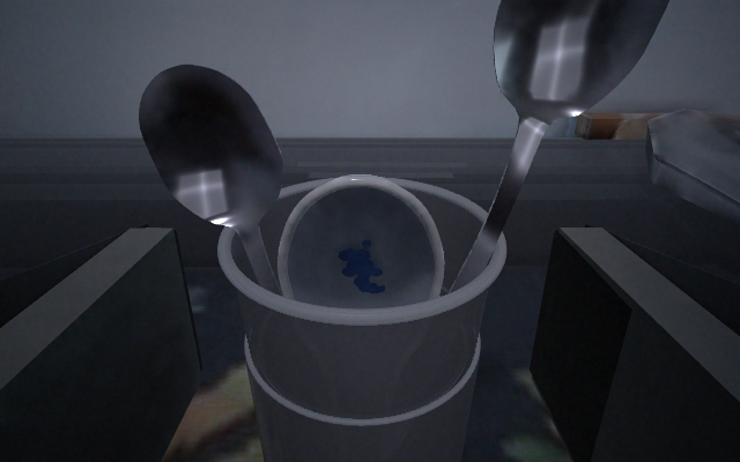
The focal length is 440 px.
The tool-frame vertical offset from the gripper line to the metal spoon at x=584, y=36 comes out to 3.9 cm up.
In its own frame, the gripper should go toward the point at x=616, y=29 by 5.7 cm to the right and 4.0 cm up.
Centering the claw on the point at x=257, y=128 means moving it 2.8 cm to the left and 1.8 cm up.
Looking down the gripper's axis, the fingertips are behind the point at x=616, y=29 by 4.9 cm.
